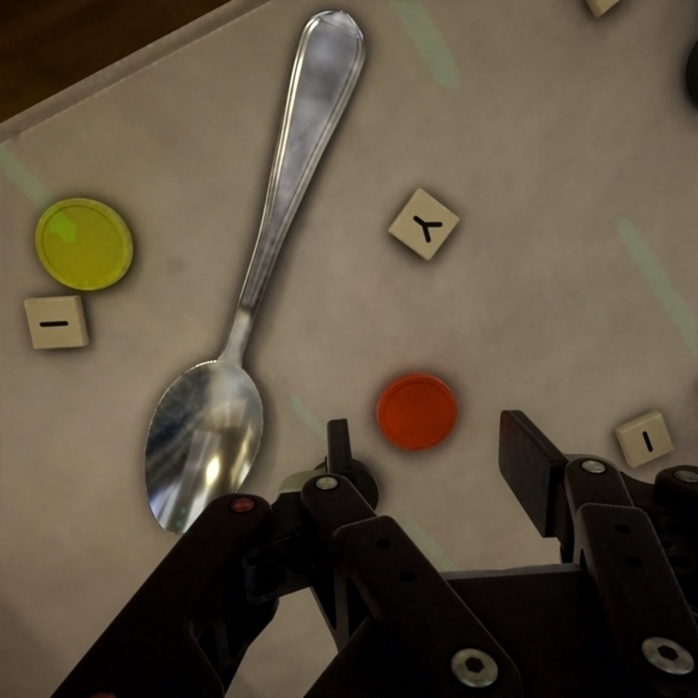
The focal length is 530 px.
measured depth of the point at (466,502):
0.235m.
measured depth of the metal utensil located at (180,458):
0.213m.
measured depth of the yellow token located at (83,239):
0.190m.
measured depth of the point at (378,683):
0.073m.
